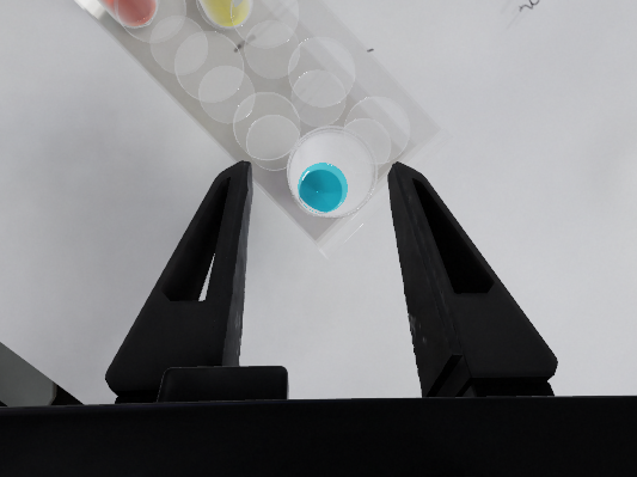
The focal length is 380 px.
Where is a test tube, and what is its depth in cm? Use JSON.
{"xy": [334, 171], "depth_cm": 20.0}
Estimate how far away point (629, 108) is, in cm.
25.5
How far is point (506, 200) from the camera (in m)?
0.255
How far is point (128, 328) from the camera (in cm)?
25.0
